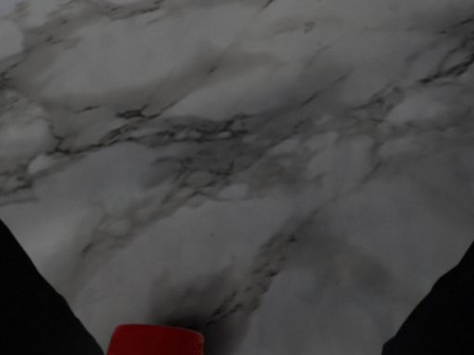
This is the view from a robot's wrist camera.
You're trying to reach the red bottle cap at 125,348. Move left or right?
I'd say left.
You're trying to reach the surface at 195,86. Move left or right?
I'd say left.
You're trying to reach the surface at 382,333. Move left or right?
I'd say right.
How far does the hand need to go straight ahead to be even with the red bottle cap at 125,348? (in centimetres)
The red bottle cap at 125,348: 4.0cm.
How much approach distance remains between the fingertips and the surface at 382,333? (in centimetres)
Looks like 5.7cm.
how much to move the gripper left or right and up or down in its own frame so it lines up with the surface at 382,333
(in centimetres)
It's 5.0cm to the right and 2.4cm down.
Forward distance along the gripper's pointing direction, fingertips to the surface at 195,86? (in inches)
Roughly 4.4in ahead of the tips.
